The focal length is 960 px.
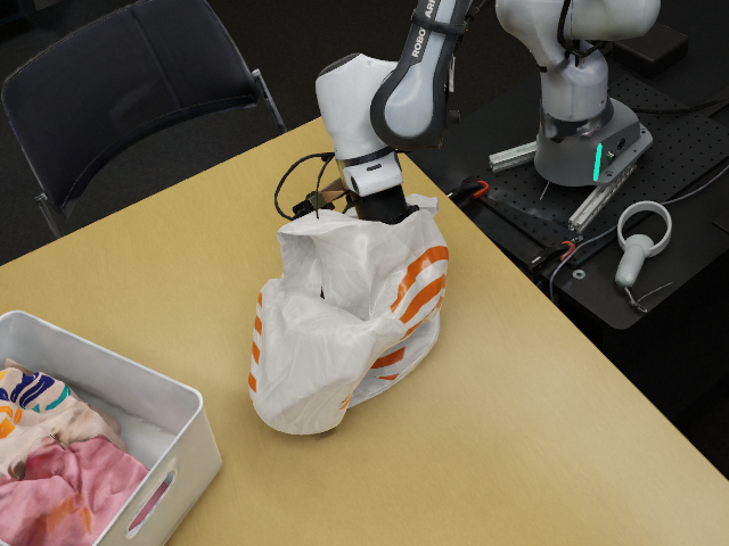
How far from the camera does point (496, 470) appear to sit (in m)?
1.347

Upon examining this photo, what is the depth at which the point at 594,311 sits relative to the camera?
161.2 cm

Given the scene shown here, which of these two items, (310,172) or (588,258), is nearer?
(588,258)

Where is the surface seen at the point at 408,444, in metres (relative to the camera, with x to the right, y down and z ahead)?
(0.063, 0.248, 1.393)

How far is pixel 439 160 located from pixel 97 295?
71.0 centimetres

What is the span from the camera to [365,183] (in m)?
1.315

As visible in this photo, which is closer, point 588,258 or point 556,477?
point 556,477

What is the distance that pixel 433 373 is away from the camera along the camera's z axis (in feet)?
4.823

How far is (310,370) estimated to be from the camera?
4.278 feet

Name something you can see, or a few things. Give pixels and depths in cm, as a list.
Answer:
- controller (623, 279): 160.9 cm
- chair (183, 61): 202.3 cm

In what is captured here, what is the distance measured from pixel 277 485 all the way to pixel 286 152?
722 millimetres

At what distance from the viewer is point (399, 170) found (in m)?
1.321

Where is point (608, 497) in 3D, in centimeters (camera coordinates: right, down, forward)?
(32.9, 30.3, 129.7)

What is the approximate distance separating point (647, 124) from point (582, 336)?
0.597 m

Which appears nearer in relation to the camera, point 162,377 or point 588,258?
point 162,377

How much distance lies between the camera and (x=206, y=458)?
1.351 m

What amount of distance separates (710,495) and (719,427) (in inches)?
50.19

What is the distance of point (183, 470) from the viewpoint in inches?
51.29
